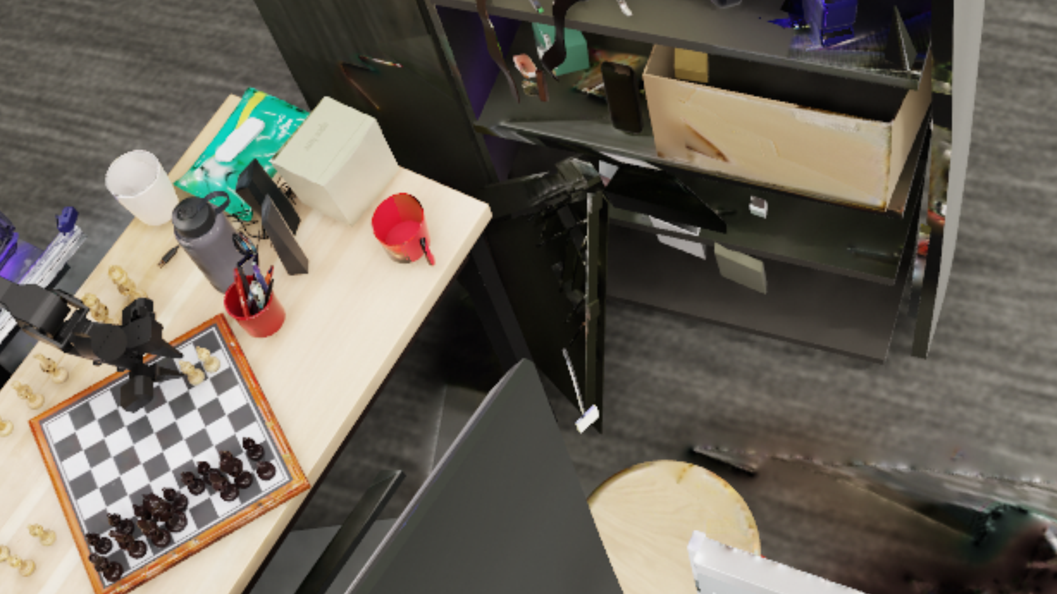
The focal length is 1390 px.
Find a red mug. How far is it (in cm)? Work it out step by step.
Location: (401, 226)
Endpoints: (392, 196), (408, 263)
Apparent span = sqrt((408 - 392)^2 + (263 - 196)^2) = 69 px
True span: about 11.8 cm
Distance from the camera = focal length * true span / apparent span = 1390 * 11.8 / 69 = 237.7 cm
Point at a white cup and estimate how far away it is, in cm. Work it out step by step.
Location: (143, 186)
Endpoints: (125, 207), (163, 169)
Apparent span = sqrt((163 - 125)^2 + (207 - 169)^2) = 54 px
True span: about 9.5 cm
Distance from the camera = focal length * true span / apparent span = 1390 * 9.5 / 54 = 244.5 cm
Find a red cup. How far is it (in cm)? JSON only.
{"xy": [259, 327], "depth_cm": 234.4}
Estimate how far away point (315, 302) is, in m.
2.397
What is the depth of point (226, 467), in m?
2.166
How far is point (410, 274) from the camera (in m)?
2.391
